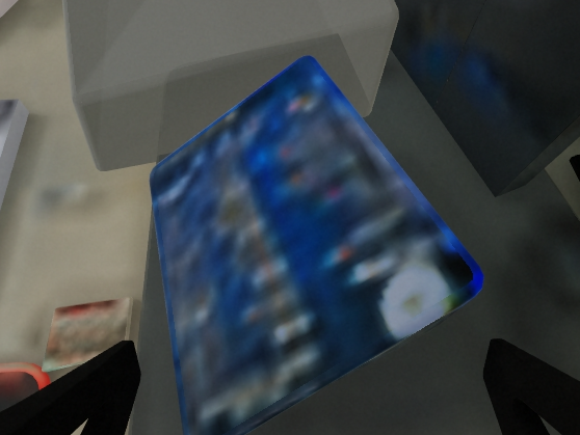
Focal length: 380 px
Q: Any idea how far the small flat packet at (x=87, y=326) is from pixel (x=195, y=190) (centimeters)? Tell me briefly.
A: About 7.0cm apart.
Q: Please identify which of pixel (x=527, y=145) and pixel (x=379, y=265) is nearest the camera. Answer in a sentence.
A: Pretty sure it's pixel (x=379, y=265).
Q: which of pixel (x=391, y=290) and pixel (x=410, y=354) does the camera see from farther away
Answer in a sentence.
A: The farther one is pixel (x=410, y=354).
Q: What is the depth value of the small flat packet at (x=87, y=326) (centimeters)? Answer in a sentence.
A: I'd say 14.8cm.
Q: How far off is pixel (x=410, y=354) from pixel (x=391, y=290) (centimeters)? Tell me briefly.
A: Looks like 5.5cm.
